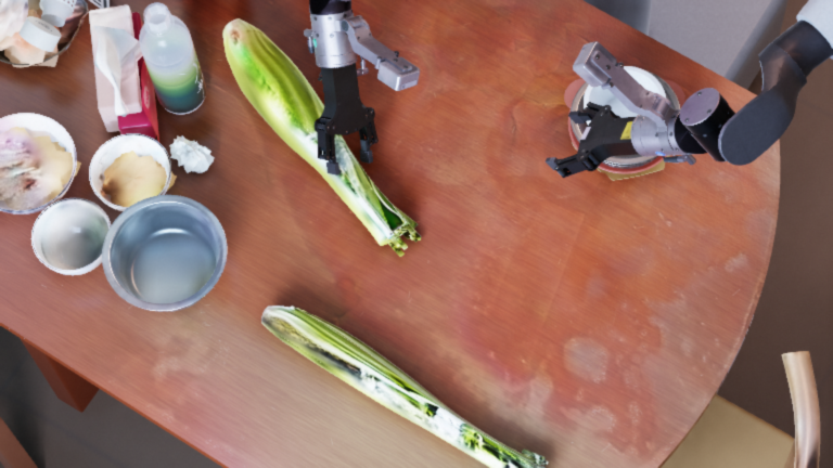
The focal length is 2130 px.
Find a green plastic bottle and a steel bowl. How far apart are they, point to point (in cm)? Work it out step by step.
Green plastic bottle: pixel (177, 51), depth ≈ 286.9 cm
Steel bowl: pixel (174, 265), depth ≈ 294.2 cm
Offset across the image ≈ 29.0 cm
Depth offset = 294.2 - 286.9 = 7.3 cm
Total distance = √(offset across the image² + depth offset²) = √(29.0² + 7.3²) = 29.9 cm
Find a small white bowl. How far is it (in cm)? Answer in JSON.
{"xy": [80, 221], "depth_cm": 295.4}
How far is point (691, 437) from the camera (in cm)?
313.8
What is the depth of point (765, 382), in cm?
363.6
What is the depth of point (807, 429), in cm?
284.9
